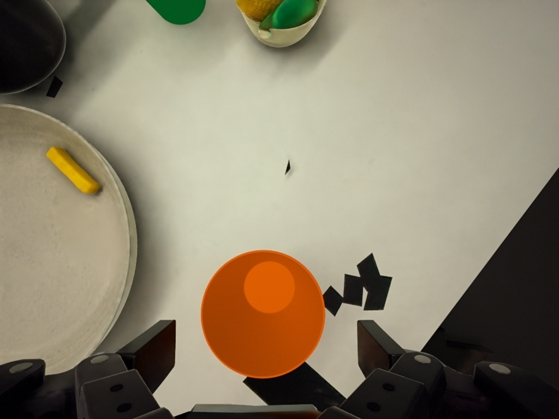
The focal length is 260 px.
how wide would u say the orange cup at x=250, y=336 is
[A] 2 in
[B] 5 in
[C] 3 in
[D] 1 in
C
